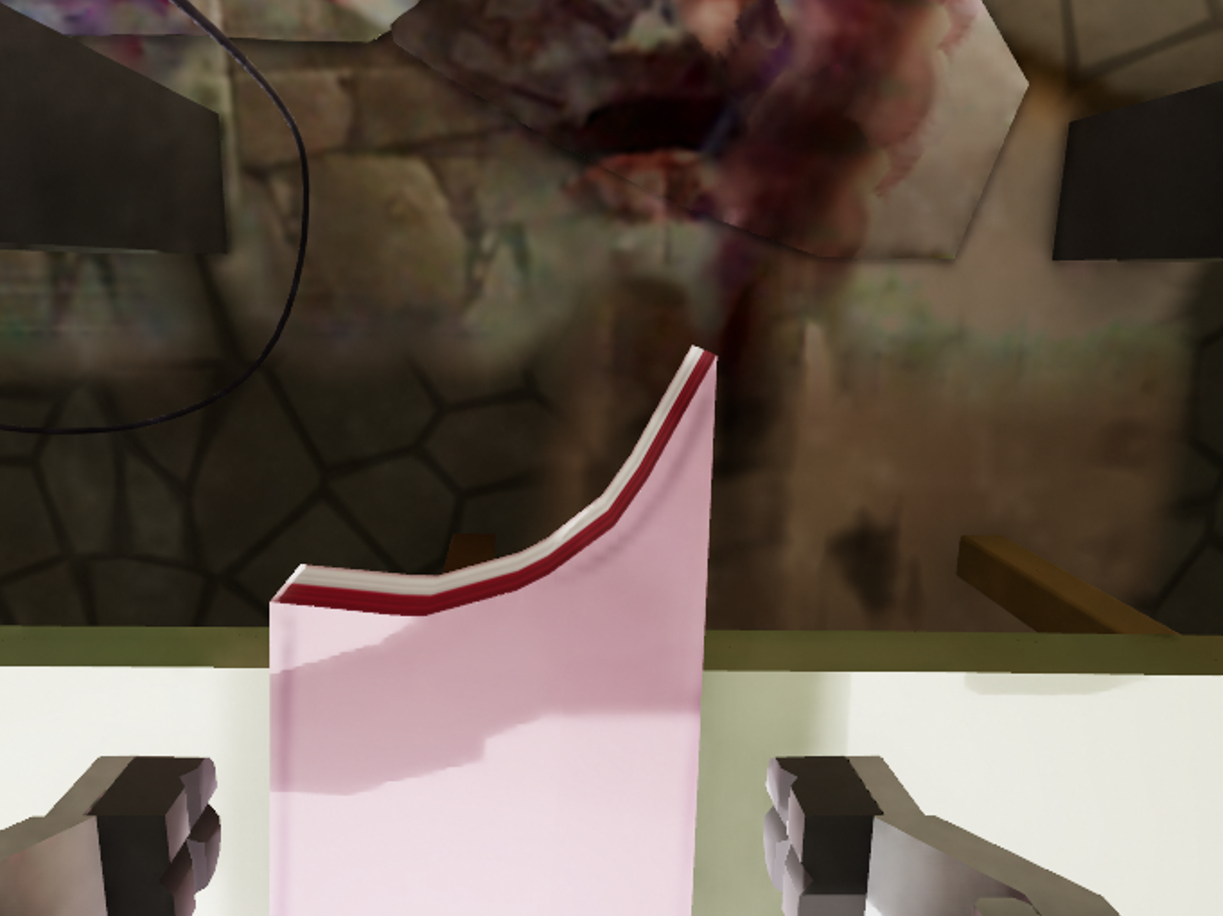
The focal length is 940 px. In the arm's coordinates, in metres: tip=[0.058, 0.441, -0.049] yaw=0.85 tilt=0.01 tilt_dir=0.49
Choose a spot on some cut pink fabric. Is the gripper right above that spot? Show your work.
Cut pink fabric: pixel (564, 661)
Going straight down, the gripper lands at: (493, 776)
Offset right in the image ≈ 0.010 m
Offset up in the image ≈ 0.018 m
Image right, in the arm's axes = (cos(yaw), sin(yaw)) = (cos(0.85), sin(0.85)) = (0.660, 0.751)
Image up, in the arm's axes = (-sin(yaw), cos(yaw)) = (-0.751, 0.660)
Move = offset right * image right + offset up * image up = 0.010 * (0.660, 0.751) + 0.018 * (-0.751, 0.660) = (-0.007, 0.019) m
Target = tip + move = (0.058, 0.441) + (-0.007, 0.019) = (0.051, 0.460) m
Distance to move = sqrt((-0.007)^2 + 0.019^2) = 0.02025 m
Lined up (within 0.02 m)? 0.02025 >= 0.02, so no
